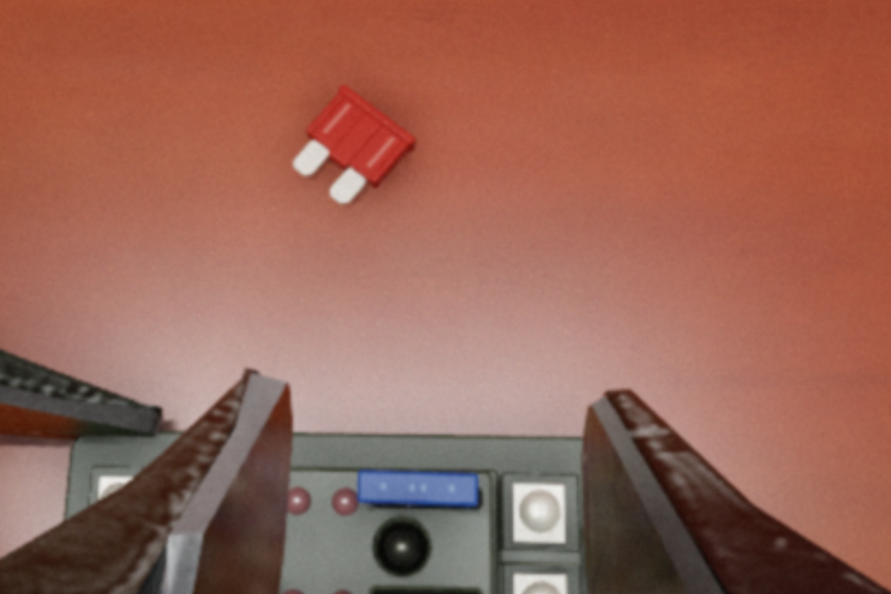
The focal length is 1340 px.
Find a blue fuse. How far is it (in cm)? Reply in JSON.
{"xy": [444, 494], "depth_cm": 21.4}
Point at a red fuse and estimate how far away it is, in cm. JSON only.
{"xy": [359, 125], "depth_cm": 27.0}
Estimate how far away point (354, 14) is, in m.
0.28
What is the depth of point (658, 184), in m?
0.27
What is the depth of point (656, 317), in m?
0.26
